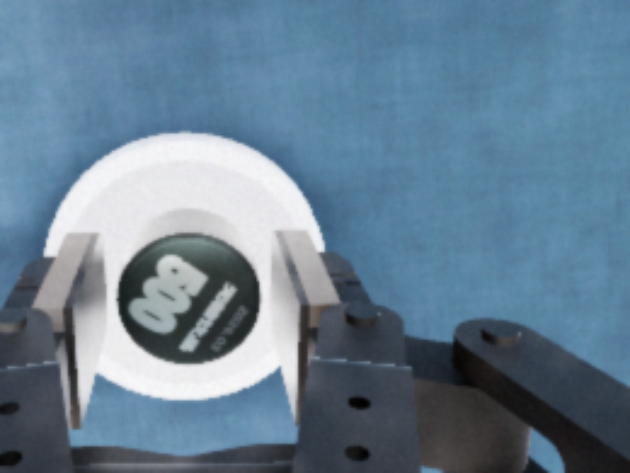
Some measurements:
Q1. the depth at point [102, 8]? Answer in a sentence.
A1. The depth of point [102, 8] is 148 mm.

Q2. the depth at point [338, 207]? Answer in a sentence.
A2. The depth of point [338, 207] is 171 mm.

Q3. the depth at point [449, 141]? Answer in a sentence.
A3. The depth of point [449, 141] is 170 mm.

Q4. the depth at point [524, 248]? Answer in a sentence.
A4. The depth of point [524, 248] is 181 mm.

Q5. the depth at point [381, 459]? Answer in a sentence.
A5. The depth of point [381, 459] is 80 mm.

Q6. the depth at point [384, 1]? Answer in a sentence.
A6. The depth of point [384, 1] is 157 mm.

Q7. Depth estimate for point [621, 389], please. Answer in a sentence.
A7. By my estimate, point [621, 389] is 105 mm from the camera.

